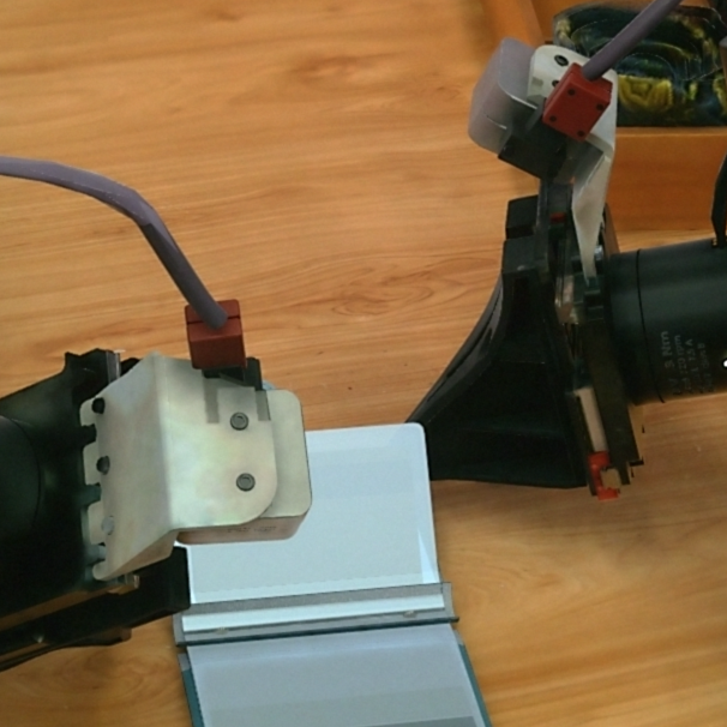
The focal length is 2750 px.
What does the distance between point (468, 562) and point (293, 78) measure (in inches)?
14.24

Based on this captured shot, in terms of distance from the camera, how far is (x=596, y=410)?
99.4 centimetres

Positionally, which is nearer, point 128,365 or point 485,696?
point 128,365

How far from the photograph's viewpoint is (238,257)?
3.954 feet

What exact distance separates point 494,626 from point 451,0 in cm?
47.6

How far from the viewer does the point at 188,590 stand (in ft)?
2.88

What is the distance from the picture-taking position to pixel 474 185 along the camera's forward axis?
1263 millimetres

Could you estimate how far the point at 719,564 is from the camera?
1.06 m

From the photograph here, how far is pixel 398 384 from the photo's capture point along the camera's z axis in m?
1.14

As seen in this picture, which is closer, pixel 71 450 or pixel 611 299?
pixel 71 450

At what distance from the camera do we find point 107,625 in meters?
0.88

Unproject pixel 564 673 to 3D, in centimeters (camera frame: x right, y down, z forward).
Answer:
(7.3, 11.3, 100.1)

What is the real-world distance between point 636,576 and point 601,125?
18.9cm

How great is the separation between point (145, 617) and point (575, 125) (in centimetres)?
22.1

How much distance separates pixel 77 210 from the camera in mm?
1228

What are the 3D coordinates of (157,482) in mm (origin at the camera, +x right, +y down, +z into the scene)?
(-62, 36, 832)

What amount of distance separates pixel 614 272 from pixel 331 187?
0.29 m

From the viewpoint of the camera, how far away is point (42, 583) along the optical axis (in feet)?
2.86

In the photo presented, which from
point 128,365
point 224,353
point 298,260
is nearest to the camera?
point 224,353

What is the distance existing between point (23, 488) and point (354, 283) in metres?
0.36

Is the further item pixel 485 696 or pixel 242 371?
pixel 485 696

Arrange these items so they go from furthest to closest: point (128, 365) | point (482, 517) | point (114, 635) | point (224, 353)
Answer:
point (482, 517) → point (114, 635) → point (128, 365) → point (224, 353)

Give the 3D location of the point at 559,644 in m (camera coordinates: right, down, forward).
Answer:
(0.072, 0.104, 1.014)
